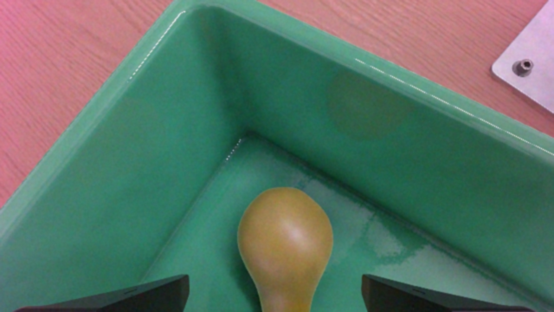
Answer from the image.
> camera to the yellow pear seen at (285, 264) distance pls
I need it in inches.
Roughly 7.7 in from the viewpoint.
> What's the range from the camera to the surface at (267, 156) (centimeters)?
Depth: 27.6 cm.
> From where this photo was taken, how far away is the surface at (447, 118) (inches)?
I'd estimate 5.8 in.
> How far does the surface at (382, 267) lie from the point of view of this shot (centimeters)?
24.7 cm, roughly.
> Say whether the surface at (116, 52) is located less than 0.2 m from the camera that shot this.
No
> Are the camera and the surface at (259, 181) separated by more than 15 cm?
Yes
